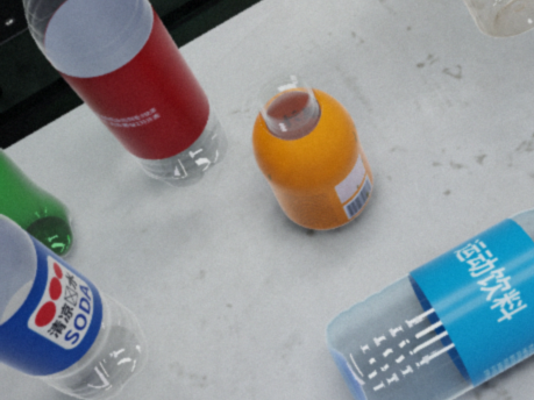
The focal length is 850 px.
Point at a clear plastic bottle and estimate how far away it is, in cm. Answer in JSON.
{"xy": [116, 52], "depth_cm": 45.3}
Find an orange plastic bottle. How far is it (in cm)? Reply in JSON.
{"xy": [328, 165], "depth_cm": 49.3}
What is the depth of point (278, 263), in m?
0.559
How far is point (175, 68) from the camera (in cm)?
50.1
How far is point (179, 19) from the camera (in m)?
0.673
